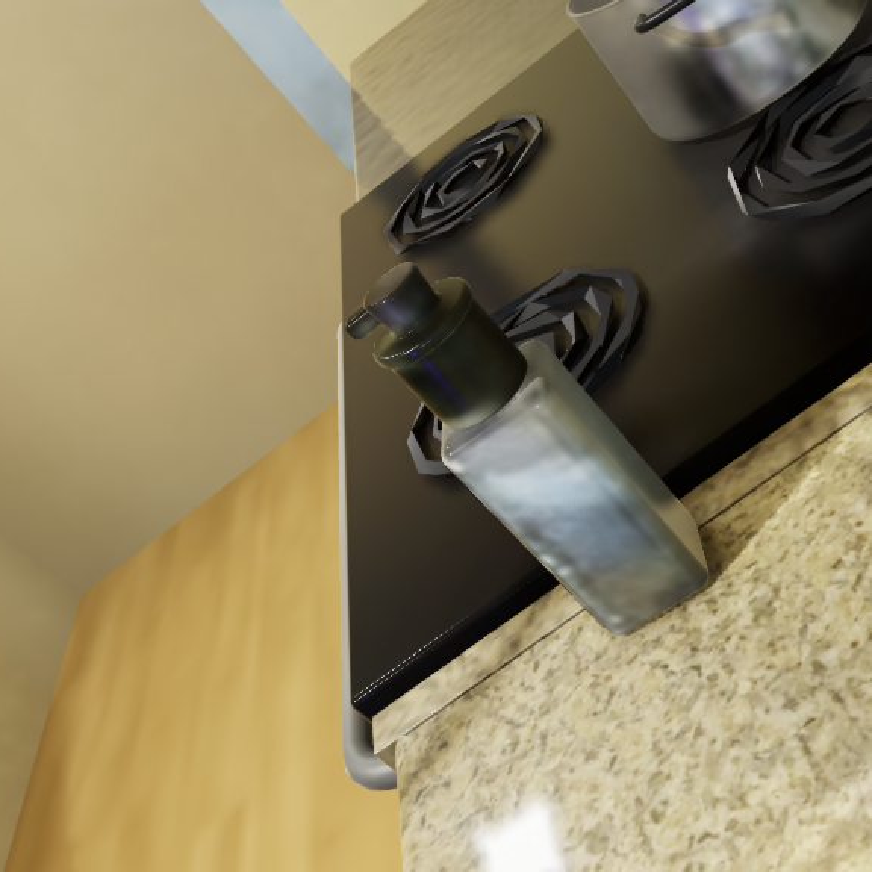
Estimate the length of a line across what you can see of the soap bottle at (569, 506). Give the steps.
Physical size: about 6.5 cm
Endpoints: (526, 549), (631, 446)
Apparent size = sqrt((631 - 526)^2 + (549 - 446)^2) = 147 px
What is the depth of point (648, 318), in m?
0.706
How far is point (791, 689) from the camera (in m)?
0.462
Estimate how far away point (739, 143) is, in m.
0.799
